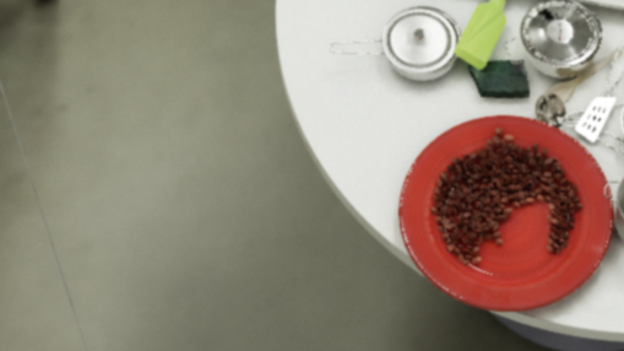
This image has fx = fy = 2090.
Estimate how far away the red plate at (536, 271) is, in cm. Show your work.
Actual span ≈ 26.0 cm
Edges: (398, 213), (614, 213)
Span in the image = 614 − 398 = 216 px
Distance from the camera = focal length × actual span / span in the image = 2090 × 26.0 / 216 = 251.6 cm
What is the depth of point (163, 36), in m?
3.51
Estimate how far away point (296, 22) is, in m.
2.69
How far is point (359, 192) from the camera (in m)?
2.56
